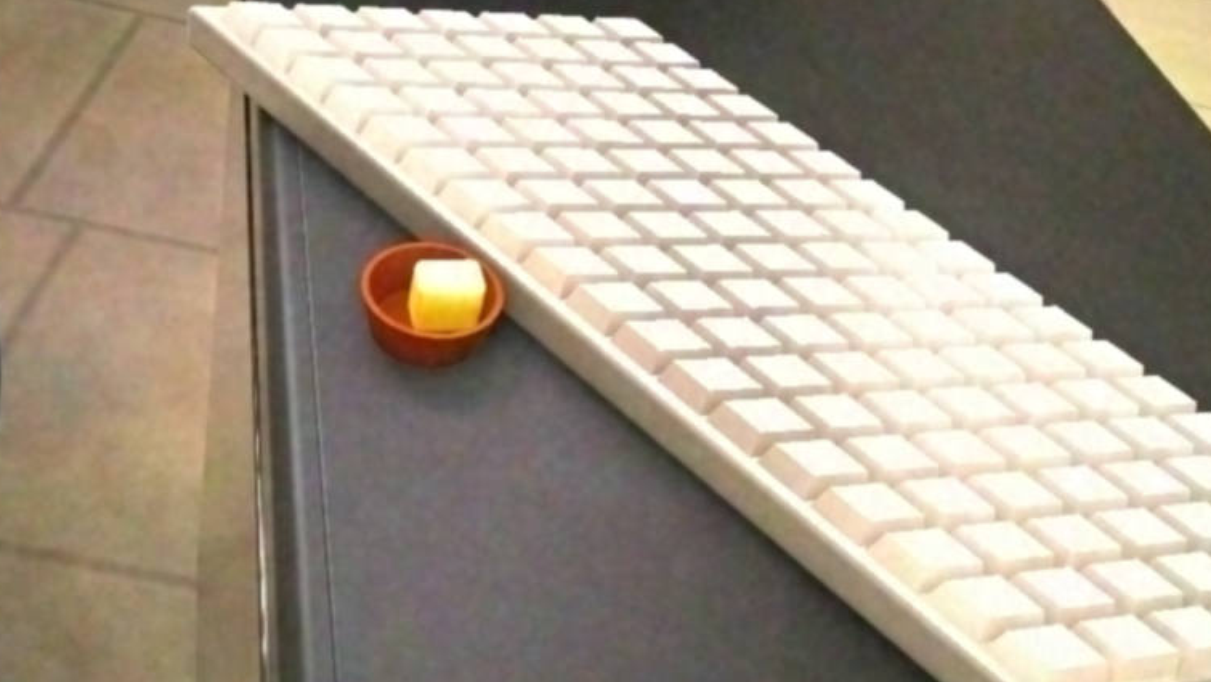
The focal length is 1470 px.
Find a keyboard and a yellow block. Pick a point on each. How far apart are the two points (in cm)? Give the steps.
Keyboard: pixel (576, 146), depth ≈ 49.3 cm
Yellow block: pixel (453, 284), depth ≈ 42.9 cm
Gap across the image ≈ 5.4 cm
Depth gap = 49.3 - 42.9 = 6.4 cm
Total distance = √(gap across the image² + depth gap²) = √(5.4² + 6.4²) = 8.4 cm
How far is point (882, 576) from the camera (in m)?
0.386
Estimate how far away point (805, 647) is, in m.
0.385
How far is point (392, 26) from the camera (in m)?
0.520
